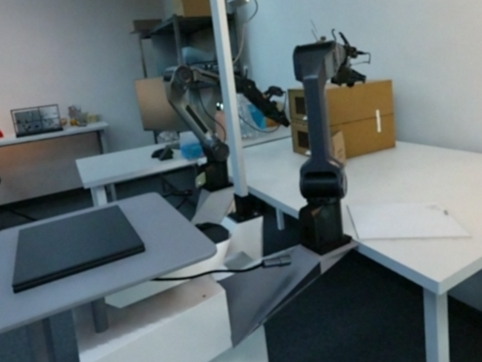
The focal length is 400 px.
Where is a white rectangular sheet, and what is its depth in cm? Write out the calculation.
Pixel: (406, 227)
Opposite edges: (351, 222), (455, 220)
Size in the image = √((455 − 351)² + (222 − 220)²) = 104 px
Physical size ≈ 23.7 cm
Depth = focal length × physical size ÷ size in the image = 400 × 23.7 ÷ 104 = 91.2 cm
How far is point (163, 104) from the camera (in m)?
2.09
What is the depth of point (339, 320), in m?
1.74
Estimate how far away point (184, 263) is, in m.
0.76
